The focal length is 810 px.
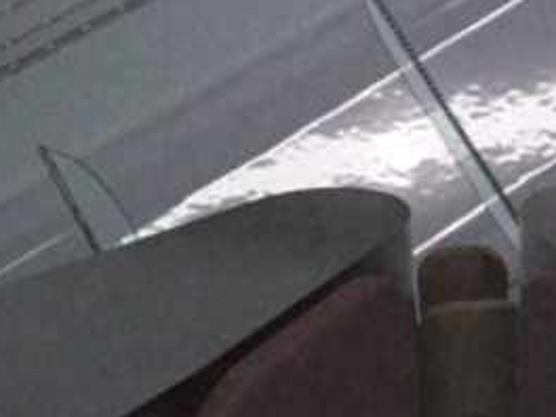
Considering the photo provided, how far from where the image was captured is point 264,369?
0.210 feet

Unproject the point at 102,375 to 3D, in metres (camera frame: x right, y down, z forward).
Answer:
(-0.012, 0.011, 0.063)

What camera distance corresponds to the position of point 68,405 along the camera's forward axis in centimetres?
6.0

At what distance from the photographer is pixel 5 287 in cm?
8.1

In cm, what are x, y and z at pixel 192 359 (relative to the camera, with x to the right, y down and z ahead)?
(-0.6, 1.1, 6.3)

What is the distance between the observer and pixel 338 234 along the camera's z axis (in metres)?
0.08

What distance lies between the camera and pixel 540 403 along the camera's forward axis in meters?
0.08

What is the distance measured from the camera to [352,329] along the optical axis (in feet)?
0.24

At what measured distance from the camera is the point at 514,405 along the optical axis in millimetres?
97

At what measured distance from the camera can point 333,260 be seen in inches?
3.03

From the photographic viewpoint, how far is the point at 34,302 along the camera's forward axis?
3.02 inches

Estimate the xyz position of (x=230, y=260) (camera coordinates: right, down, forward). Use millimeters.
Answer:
(-4, 5, 80)
